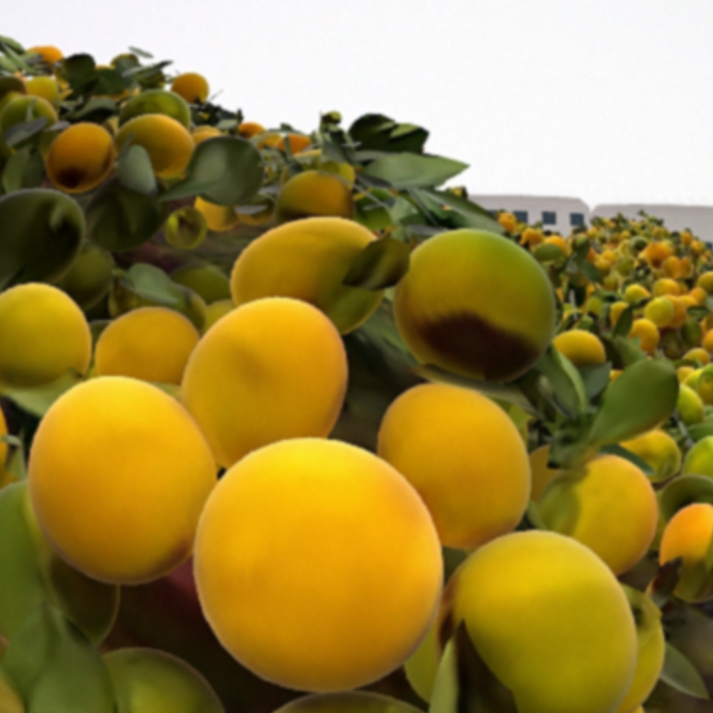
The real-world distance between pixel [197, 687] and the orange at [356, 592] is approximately 8.3 cm.
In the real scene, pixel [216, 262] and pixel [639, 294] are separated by 69.0 cm, point to point.
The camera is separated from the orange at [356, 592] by 4.7 cm.
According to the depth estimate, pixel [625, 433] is 11.4 cm from the camera.
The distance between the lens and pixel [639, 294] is 53.3 cm.
